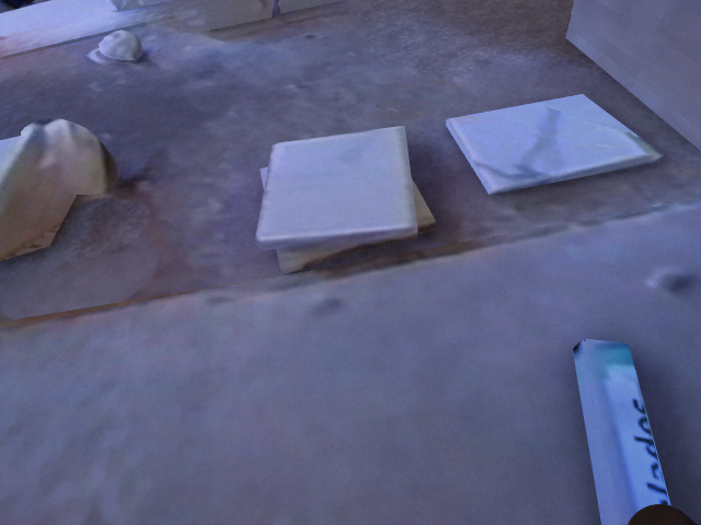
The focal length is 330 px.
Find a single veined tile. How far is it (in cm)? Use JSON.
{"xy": [596, 139], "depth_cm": 22.7}
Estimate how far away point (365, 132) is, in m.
0.254
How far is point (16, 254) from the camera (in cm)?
26.4
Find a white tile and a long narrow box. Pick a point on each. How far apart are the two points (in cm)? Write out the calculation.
White tile: at (371, 188), depth ≈ 21.8 cm
Long narrow box: at (609, 395), depth ≈ 13.0 cm
Offset across the image ≈ 13.4 cm
Depth offset = 21.8 - 13.0 = 8.8 cm
Distance = √(offset across the image² + depth offset²) = √(13.4² + 8.8²) = 16.0 cm
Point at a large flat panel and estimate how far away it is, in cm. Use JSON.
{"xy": [616, 43], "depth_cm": 26.0}
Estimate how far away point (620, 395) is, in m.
0.130
